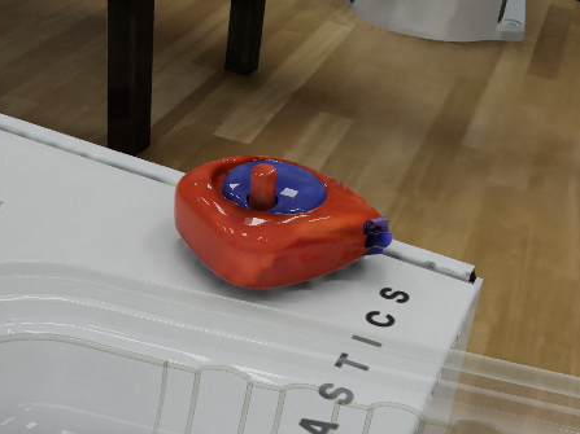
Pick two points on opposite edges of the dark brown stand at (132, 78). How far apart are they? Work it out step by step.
Actual size: about 2.6 cm
Edges: (108, 78), (151, 78)
Apparent size = 151 - 108 = 43 px
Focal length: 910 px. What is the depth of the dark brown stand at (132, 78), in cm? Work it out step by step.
Distance from the camera = focal length * actual size / apparent size = 910 * 2.6 / 43 = 55.0 cm
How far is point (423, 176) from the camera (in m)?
0.620
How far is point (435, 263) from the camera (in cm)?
33.0
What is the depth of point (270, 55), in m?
0.752
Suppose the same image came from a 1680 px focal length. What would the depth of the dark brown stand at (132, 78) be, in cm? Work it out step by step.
Distance from the camera = focal length * actual size / apparent size = 1680 * 2.6 / 43 = 101.6 cm
